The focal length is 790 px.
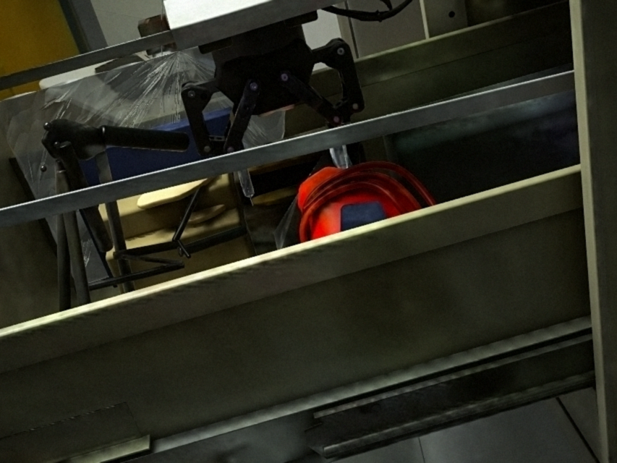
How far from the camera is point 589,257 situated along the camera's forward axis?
20.50 inches

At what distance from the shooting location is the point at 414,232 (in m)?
0.512

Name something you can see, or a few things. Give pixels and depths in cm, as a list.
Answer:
- small black tripod (74, 248): 61.9 cm

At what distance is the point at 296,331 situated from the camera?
1.784ft

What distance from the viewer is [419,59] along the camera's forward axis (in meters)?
0.792

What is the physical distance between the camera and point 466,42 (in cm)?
79.0

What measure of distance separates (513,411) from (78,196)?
27.37 inches

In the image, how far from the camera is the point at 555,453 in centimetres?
96.1

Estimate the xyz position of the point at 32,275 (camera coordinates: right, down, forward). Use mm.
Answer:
(-263, 42, 755)

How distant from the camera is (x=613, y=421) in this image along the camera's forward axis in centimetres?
58.5

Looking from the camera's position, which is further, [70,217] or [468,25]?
[468,25]

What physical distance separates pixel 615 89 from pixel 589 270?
132mm

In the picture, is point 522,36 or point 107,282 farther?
point 522,36

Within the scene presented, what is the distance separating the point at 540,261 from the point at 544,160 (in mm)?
219

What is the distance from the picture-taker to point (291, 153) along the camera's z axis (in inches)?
19.30

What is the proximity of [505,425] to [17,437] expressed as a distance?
67.2cm

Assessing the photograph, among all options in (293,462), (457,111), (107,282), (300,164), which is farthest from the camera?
(300,164)

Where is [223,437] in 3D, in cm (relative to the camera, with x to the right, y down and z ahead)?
(-6.2, 15.1, 58.0)
